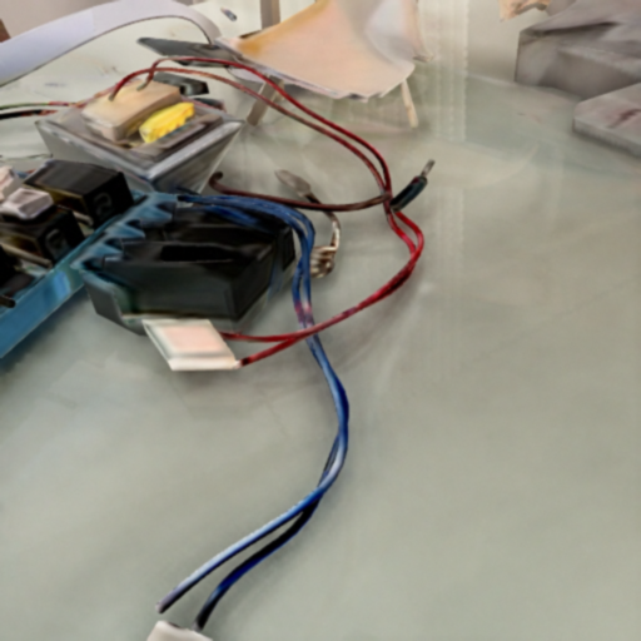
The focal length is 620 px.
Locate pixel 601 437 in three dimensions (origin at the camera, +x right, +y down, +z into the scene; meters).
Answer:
(0.060, 0.025, 0.133)

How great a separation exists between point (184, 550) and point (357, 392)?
53 millimetres

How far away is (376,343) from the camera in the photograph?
163mm

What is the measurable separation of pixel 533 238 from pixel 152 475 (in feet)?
0.416

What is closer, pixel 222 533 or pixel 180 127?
pixel 222 533

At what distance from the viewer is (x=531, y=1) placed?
24.2 centimetres

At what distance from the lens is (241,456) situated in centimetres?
14.2

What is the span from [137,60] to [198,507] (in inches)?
11.99

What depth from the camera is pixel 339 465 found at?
13.0cm

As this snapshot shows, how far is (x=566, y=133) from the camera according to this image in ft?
0.759

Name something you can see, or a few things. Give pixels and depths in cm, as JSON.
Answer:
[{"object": "curved whitish strip", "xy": [112, 15], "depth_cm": 23.9}]

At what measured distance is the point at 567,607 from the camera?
109mm

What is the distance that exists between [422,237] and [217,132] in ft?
0.262

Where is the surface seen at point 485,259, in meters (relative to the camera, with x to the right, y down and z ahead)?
(0.048, -0.018, 0.183)

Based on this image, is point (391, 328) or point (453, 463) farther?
point (391, 328)

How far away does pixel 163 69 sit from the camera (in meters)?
0.213

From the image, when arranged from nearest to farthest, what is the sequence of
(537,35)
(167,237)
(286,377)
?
(286,377), (167,237), (537,35)

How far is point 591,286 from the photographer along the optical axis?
0.168 meters
